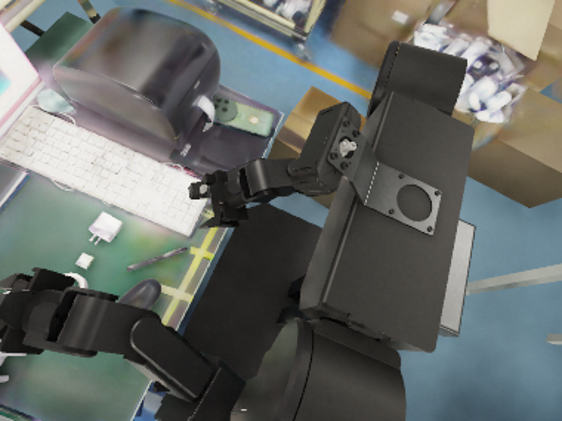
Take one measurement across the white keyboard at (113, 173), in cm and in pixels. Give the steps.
Physical size ≈ 44.3 cm
Endpoints: (11, 128), (200, 212)
Size in the image = √((200 - 11)² + (212 - 128)²) = 207 px
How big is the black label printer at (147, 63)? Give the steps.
Physical size ≈ 26.4 cm
Endpoints: (120, 122), (170, 16)
Size in the image = √((170 - 120)² + (122 - 16)²) = 117 px
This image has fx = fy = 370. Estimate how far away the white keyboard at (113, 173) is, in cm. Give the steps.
Distance = focal length × physical size / size in the image = 370 × 44.3 / 207 = 79.2 cm
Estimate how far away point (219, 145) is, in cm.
92.5
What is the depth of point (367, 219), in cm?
36.4
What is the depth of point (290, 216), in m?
1.400
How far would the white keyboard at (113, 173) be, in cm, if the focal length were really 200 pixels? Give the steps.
Distance = focal length × physical size / size in the image = 200 × 44.3 / 207 = 42.8 cm
